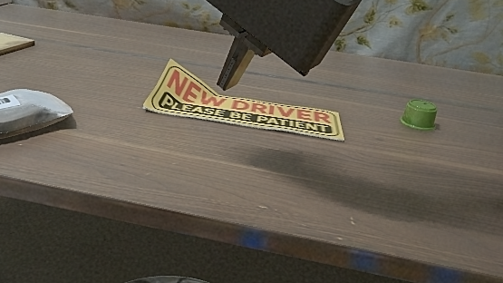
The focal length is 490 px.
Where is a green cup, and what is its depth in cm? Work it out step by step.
Pixel: (422, 113)
Edge pixels: (404, 112), (435, 117)
Span in the image = √((435 - 404)² + (117 - 112)²) = 31 px
Real span ≈ 4.3 cm
Depth = focal length × real span / span in the image = 490 × 4.3 / 31 = 68.0 cm
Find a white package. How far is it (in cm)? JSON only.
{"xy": [11, 119], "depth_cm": 54.6}
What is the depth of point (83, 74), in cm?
77.8
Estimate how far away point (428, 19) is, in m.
1.056
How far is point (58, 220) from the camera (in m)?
1.870
